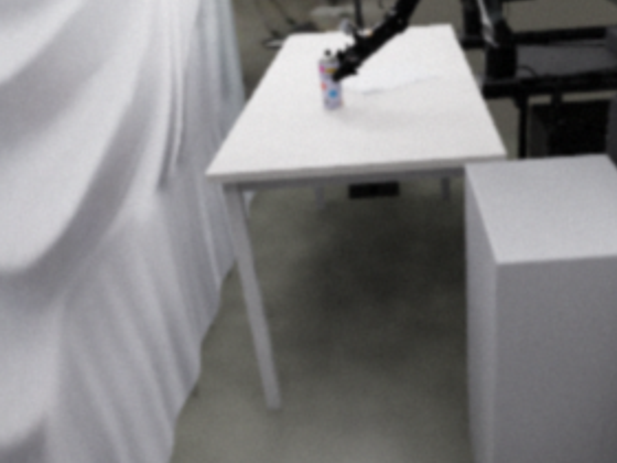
In this image, the depth of the white paper at x=395, y=73 is roughly 7.8 ft.
From the look of it, the spray can at x=333, y=102 is 6.9 ft from the camera.
In camera coordinates, the point at x=410, y=278 has a depth of 8.8 ft.
The distance between the lens and the point at x=393, y=166 is 5.7 ft.
The z-distance from the camera to the point at x=236, y=287 is 9.2 ft.
